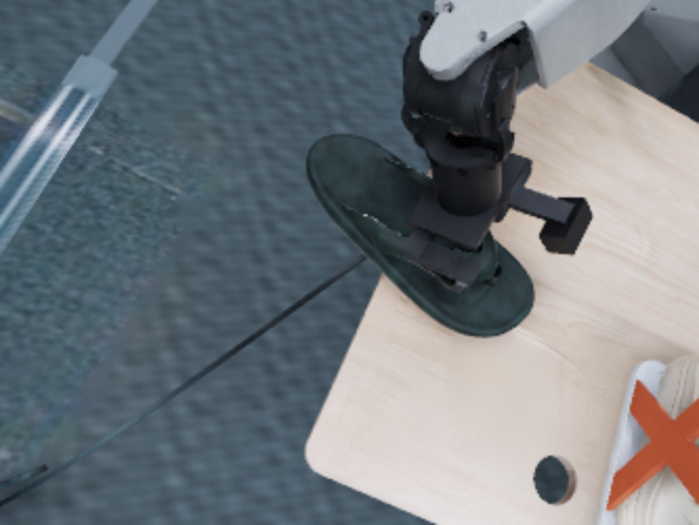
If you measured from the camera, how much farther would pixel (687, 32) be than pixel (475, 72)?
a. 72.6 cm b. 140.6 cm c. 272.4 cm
a. 72.6 cm
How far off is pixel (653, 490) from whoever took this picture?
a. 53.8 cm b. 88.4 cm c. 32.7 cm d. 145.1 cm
a. 53.8 cm
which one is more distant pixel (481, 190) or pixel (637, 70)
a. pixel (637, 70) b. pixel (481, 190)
a. pixel (637, 70)
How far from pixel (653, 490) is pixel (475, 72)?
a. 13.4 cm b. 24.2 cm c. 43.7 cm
c. 43.7 cm
